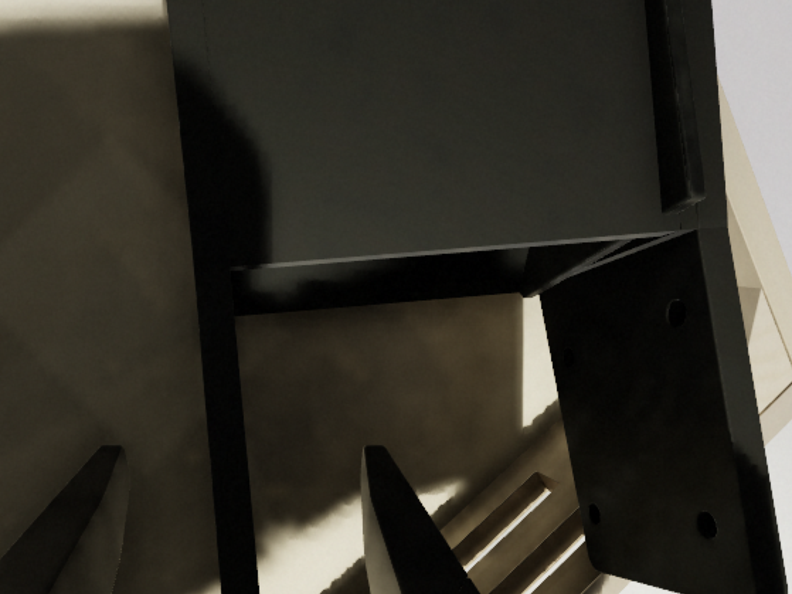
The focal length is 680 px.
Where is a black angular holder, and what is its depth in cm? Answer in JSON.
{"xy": [428, 36], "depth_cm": 10.9}
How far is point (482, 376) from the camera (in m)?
0.20
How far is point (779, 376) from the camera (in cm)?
16.7
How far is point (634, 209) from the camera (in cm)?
11.3
